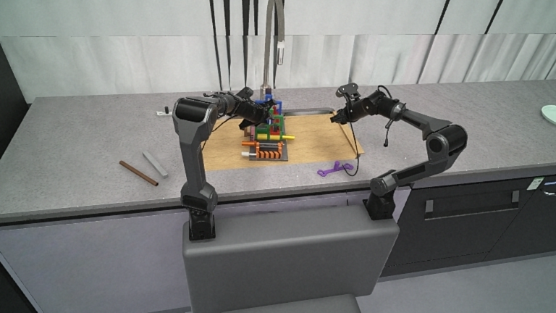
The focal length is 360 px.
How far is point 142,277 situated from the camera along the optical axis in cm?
140.6

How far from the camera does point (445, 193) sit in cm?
144.0

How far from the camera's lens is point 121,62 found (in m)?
1.50

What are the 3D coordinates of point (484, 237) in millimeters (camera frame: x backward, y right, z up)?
(-1736, 1004, -392)

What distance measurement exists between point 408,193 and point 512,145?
1.688 ft

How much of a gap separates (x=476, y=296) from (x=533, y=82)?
1.21 meters

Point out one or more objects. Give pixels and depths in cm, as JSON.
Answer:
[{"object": "pipe", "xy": [147, 179], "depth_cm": 117.9}, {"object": "square bar", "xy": [165, 175], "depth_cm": 119.5}]

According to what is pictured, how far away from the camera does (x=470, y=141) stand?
1496 millimetres

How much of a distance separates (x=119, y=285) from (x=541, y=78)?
7.823 feet

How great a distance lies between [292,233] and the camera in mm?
1152

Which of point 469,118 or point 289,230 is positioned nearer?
point 289,230

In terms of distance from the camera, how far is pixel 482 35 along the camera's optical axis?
5.754 ft

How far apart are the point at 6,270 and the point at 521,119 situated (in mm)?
2213

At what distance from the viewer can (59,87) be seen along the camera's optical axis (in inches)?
59.87

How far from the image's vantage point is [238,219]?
1180 mm

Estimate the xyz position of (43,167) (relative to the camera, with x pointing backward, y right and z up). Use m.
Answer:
(-1.205, -0.789, -0.038)

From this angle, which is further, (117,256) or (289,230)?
(117,256)

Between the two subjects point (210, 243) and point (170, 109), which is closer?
point (210, 243)
